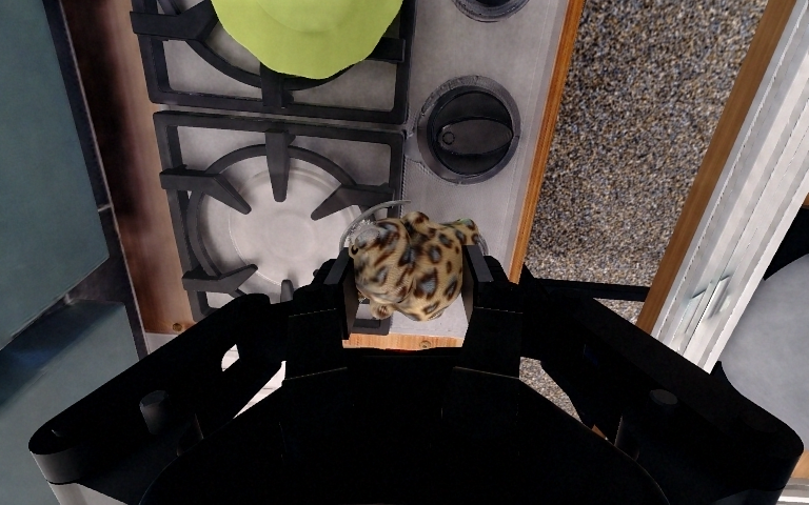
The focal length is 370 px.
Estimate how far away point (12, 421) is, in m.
0.146
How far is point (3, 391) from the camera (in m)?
0.149
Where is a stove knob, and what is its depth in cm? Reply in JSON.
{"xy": [484, 134], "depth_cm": 19.1}
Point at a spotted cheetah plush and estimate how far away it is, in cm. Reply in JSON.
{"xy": [430, 270], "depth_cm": 14.4}
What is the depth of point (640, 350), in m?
0.084
